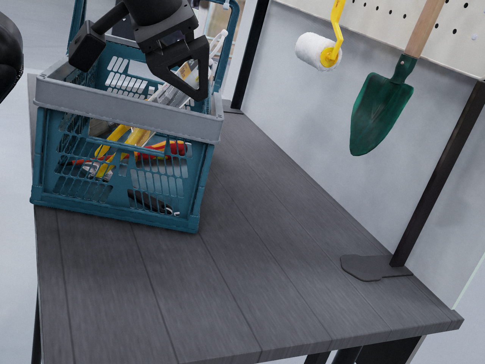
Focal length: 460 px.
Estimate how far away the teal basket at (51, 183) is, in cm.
47.2
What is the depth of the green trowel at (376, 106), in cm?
48.5
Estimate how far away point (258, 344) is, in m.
0.424
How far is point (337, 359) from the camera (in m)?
0.596
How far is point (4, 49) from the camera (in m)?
0.505
